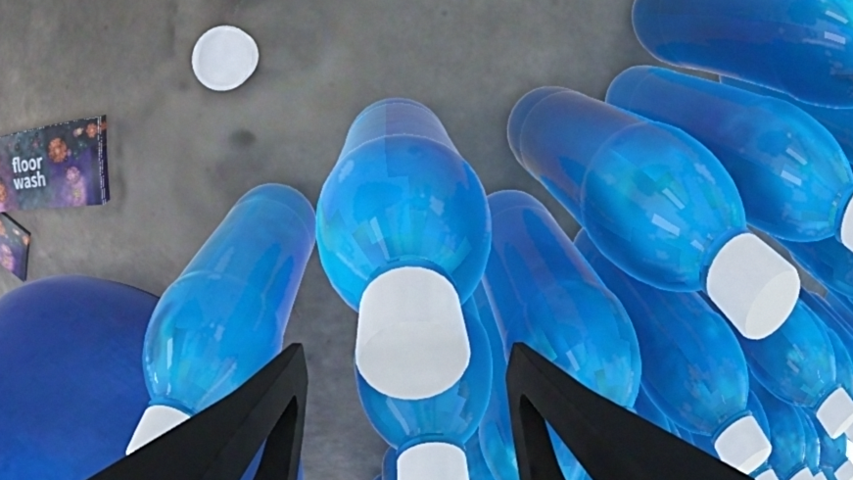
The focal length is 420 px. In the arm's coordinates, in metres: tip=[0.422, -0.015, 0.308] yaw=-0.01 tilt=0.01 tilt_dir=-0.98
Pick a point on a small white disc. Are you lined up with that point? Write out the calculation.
Small white disc: at (224, 59)
Where the gripper would land: (394, 142)
Error right in the picture ≈ -0.133 m
Error up in the picture ≈ 0.081 m
Picture right, in the arm's axes = (cos(yaw), sin(yaw)) = (cos(-0.01), sin(-0.01)) = (1.000, -0.010)
Picture up, in the arm's axes = (-sin(yaw), cos(yaw)) = (0.010, 1.000)
Move = error right * picture right + error up * picture up = -0.133 * (1.000, -0.010) + 0.081 * (0.010, 1.000) = (-0.132, 0.082) m
Goal = tip + move = (0.422, -0.015) + (-0.132, 0.082) = (0.290, 0.067) m
Distance to move = sqrt((-0.132)^2 + 0.082^2) = 0.155 m
Lined up (within 0.02 m)? 0.155 >= 0.02, so no
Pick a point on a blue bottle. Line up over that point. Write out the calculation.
Blue bottle: at (613, 151)
Where the gripper would land: (394, 142)
Error right in the picture ≈ 0.095 m
Error up in the picture ≈ 0.043 m, after correcting for the viewing angle (in raw pixels, the point is below the landing spot)
Picture right, in the arm's axes = (cos(yaw), sin(yaw)) = (cos(-0.01), sin(-0.01)) = (1.000, -0.010)
Picture up, in the arm's axes = (-sin(yaw), cos(yaw)) = (0.010, 1.000)
Move = error right * picture right + error up * picture up = 0.095 * (1.000, -0.010) + 0.043 * (0.010, 1.000) = (0.095, 0.042) m
Goal = tip + move = (0.422, -0.015) + (0.095, 0.042) = (0.517, 0.027) m
Distance to move = sqrt(0.095^2 + 0.042^2) = 0.104 m
Lined up before moving (within 0.02 m)? 0.104 >= 0.02, so no
